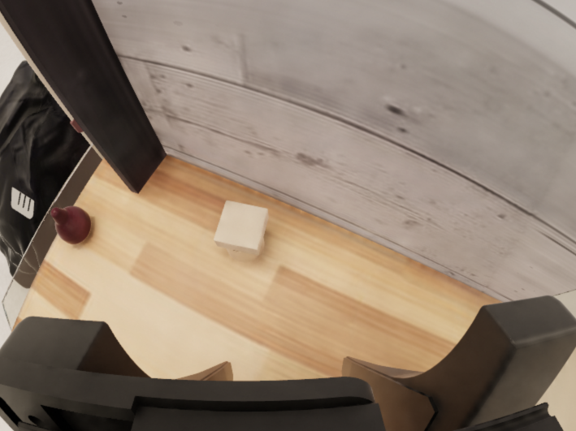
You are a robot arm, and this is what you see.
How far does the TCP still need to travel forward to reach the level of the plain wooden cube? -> Roughly 8.0 centimetres.
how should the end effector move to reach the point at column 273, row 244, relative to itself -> Left 0.6 centimetres; up 0.3 centimetres; forward 11.3 centimetres.
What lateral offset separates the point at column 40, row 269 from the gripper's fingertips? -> Left 21.2 centimetres.
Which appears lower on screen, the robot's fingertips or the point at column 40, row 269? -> The robot's fingertips.
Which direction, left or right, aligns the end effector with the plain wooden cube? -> Left.
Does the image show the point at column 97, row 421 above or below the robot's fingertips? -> Below.
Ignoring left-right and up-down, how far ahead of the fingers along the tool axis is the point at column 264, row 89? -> Roughly 5.8 centimetres.
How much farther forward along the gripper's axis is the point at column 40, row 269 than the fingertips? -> Roughly 10.1 centimetres.
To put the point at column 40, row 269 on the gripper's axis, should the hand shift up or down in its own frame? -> Down.
